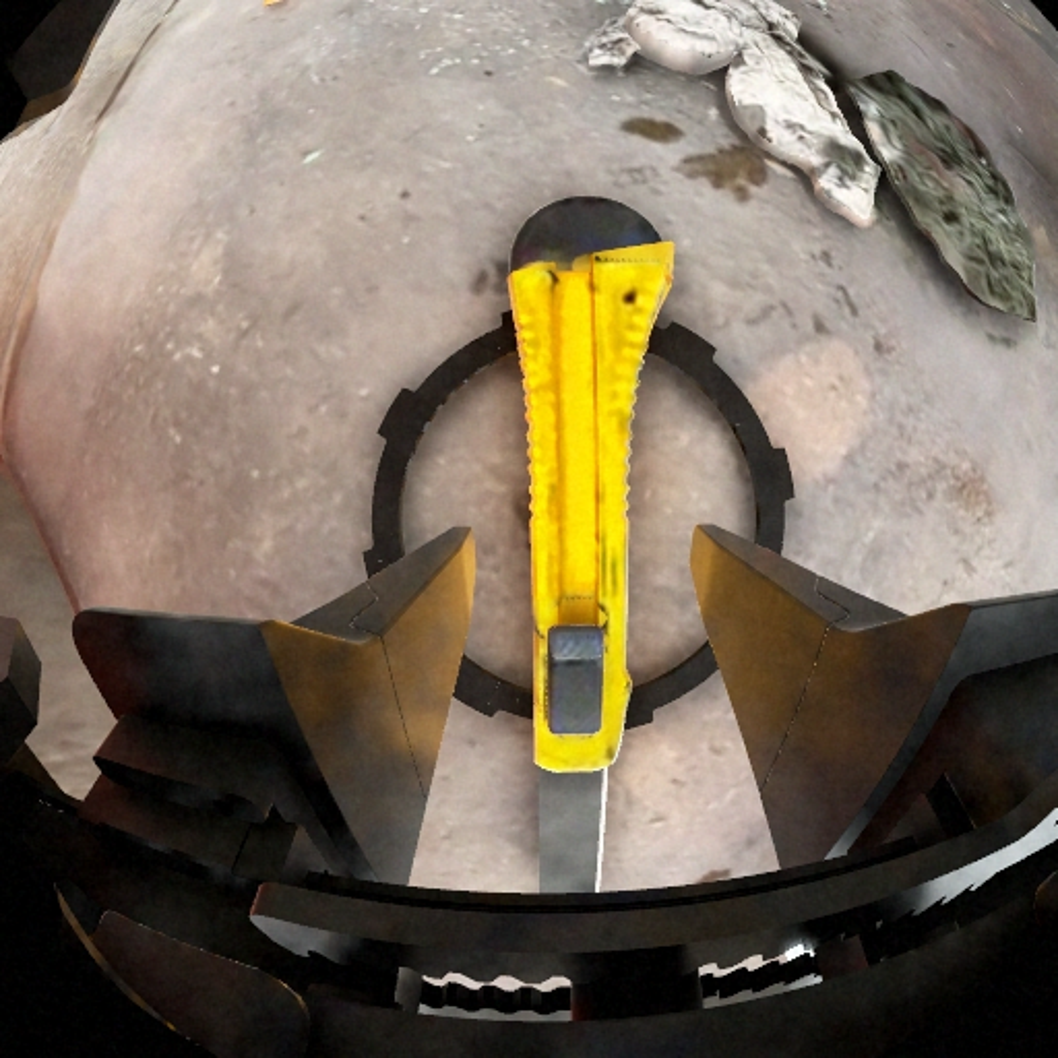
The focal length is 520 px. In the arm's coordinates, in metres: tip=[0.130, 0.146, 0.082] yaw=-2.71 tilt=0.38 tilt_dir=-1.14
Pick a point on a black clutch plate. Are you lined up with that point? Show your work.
Black clutch plate: at (383, 552)
Going straight down, the gripper lands at: (580, 542)
Offset right in the picture ≈ -0.052 m
Offset up in the picture ≈ -0.003 m
Picture right, in the arm's axes = (cos(yaw), sin(yaw)) = (cos(-2.71), sin(-2.71)) = (-0.908, -0.418)
Picture up, in the arm's axes = (-sin(yaw), cos(yaw)) = (0.418, -0.908)
Move = offset right × picture right + offset up × picture up = -0.052 × (-0.908, -0.418) + (-0.003) × (0.418, -0.908) = (0.046, 0.024) m
Target = tip + move = (0.130, 0.146) + (0.046, 0.024) = (0.176, 0.170) m
Length of the move = √(0.046² + 0.024²) = 0.052 m
Lined up (within 0.02 m)? 0.052 ≥ 0.02, so no
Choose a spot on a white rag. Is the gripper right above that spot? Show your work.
White rag: at (682, 36)
Going straight down, the gripper lands at: (580, 542)
Offset right in the picture ≈ 0.040 m
Offset up in the picture ≈ 0.162 m
Picture right, in the arm's axes = (cos(yaw), sin(yaw)) = (cos(-2.71), sin(-2.71)) = (-0.908, -0.418)
Picture up, in the arm's axes = (-sin(yaw), cos(yaw)) = (0.418, -0.908)
Move = offset right × picture right + offset up × picture up = 0.040 × (-0.908, -0.418) + 0.162 × (0.418, -0.908) = (0.031, -0.164) m
Target = tip + move = (0.130, 0.146) + (0.031, -0.164) = (0.161, -0.018) m
Length of the move = √(0.031² + (-0.164)²) = 0.167 m
Lined up (within 0.02 m)? 0.167 ≥ 0.02, so no
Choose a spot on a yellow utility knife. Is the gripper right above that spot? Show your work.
Yellow utility knife: at (610, 273)
Going straight down, the gripper lands at: (580, 542)
Offset right in the picture ≈ 0.009 m
Offset up in the picture ≈ 0.066 m
Picture right, in the arm's axes = (cos(yaw), sin(yaw)) = (cos(-2.71), sin(-2.71)) = (-0.908, -0.418)
Picture up, in the arm's axes = (-sin(yaw), cos(yaw)) = (0.418, -0.908)
Move = offset right × picture right + offset up × picture up = 0.009 × (-0.908, -0.418) + 0.066 × (0.418, -0.908) = (0.019, -0.064) m
Target = tip + move = (0.130, 0.146) + (0.019, -0.064) = (0.149, 0.082) m
Length of the move = √(0.019² + (-0.064)²) = 0.067 m
Lined up (within 0.02 m)? 0.067 ≥ 0.02, so no
